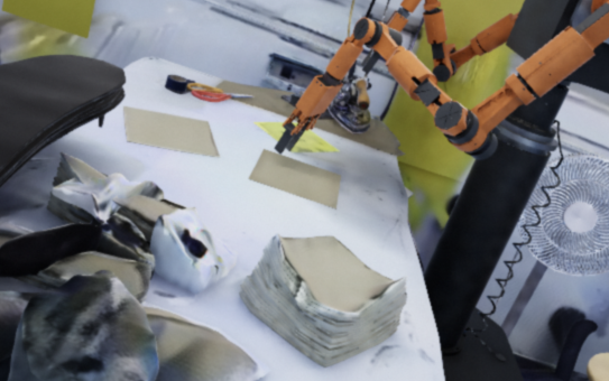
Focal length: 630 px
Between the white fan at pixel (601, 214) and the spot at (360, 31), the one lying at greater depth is the white fan at pixel (601, 214).
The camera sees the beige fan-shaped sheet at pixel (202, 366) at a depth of 76 centimeters.
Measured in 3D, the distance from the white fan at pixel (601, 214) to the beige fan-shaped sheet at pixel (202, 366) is 148 centimeters.
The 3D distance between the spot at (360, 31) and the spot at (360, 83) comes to 59 centimeters.
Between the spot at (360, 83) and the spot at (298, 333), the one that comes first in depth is the spot at (298, 333).
